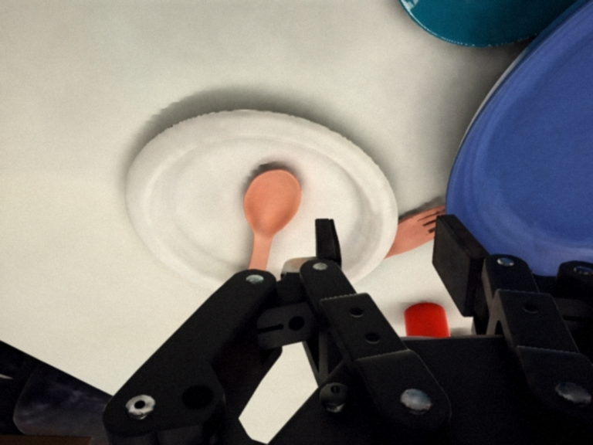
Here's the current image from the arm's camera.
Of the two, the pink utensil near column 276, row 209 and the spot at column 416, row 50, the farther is the pink utensil near column 276, row 209.
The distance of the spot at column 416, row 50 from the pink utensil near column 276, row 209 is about 13.0 cm.
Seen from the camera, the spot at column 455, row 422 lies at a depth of 7.7 cm.
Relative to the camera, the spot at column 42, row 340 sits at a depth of 46.7 cm.
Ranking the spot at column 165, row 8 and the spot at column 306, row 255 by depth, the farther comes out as the spot at column 306, row 255.
